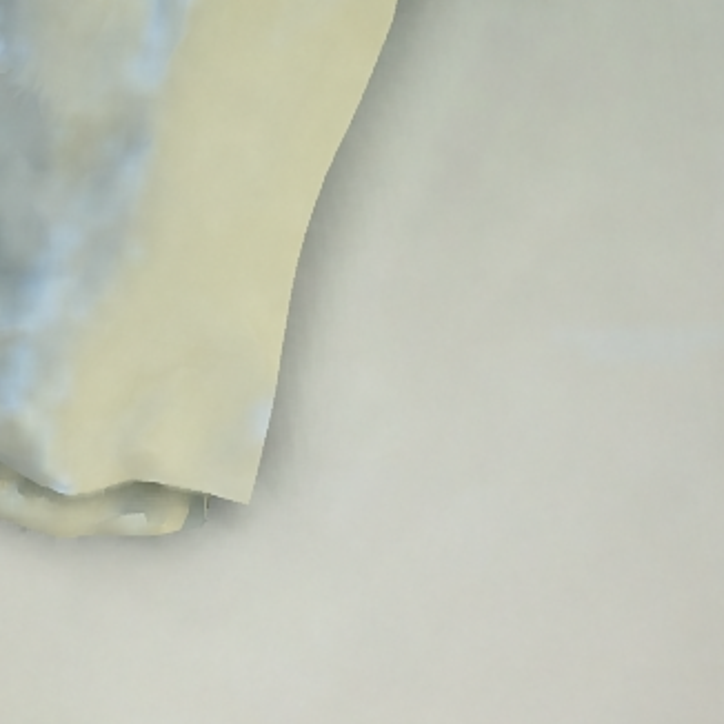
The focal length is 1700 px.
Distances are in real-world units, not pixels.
The straight-line distance between the spot at [192, 418] and the spot at [294, 112] is 6 cm.
From the viewpoint of this photo, the spot at [294, 112] is 25 cm away.
Measured from the camera, the spot at [589, 356] is 30 cm away.
